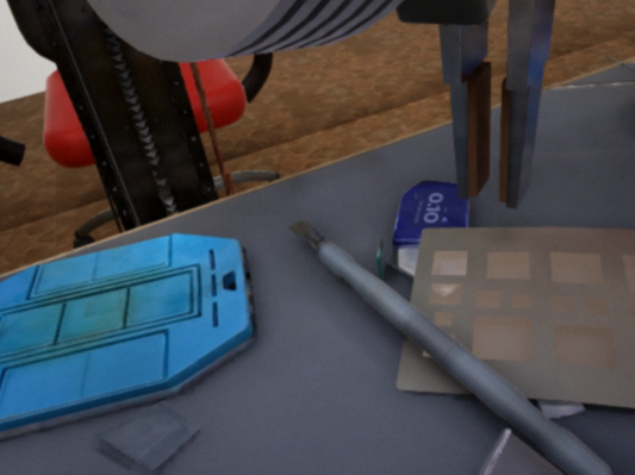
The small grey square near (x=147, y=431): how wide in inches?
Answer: 0.8
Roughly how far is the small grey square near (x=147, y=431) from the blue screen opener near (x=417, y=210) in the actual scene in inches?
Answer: 5.7
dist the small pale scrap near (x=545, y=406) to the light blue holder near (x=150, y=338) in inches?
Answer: 5.5
